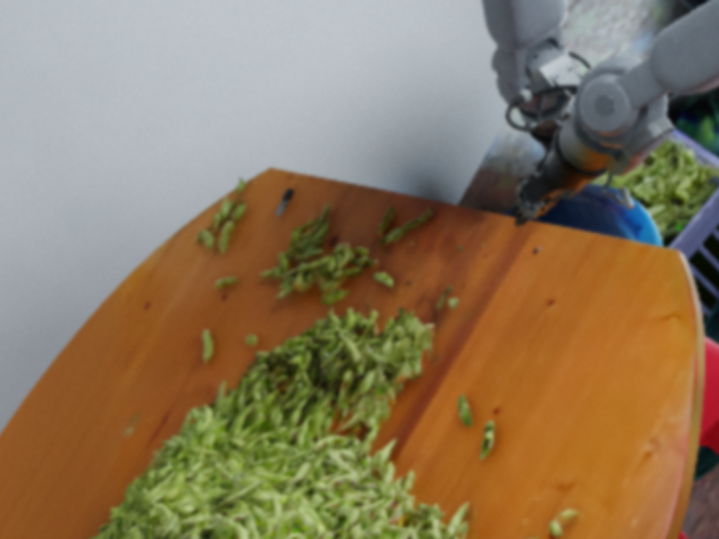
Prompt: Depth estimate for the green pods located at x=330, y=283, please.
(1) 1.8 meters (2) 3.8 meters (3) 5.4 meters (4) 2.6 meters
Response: (2)

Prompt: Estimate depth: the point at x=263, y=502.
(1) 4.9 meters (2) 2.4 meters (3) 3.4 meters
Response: (3)

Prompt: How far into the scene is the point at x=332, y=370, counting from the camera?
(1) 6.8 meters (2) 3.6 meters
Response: (2)

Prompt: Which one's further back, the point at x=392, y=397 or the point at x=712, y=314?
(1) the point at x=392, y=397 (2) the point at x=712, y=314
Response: (2)

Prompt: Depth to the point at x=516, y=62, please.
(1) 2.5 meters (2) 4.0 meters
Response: (2)

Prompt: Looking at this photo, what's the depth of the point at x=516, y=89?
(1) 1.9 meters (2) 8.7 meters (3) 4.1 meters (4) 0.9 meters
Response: (3)

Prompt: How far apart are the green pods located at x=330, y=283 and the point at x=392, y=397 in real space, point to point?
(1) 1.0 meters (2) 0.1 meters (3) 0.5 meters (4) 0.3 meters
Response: (4)

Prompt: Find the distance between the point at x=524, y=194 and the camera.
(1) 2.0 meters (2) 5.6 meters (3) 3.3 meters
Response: (3)

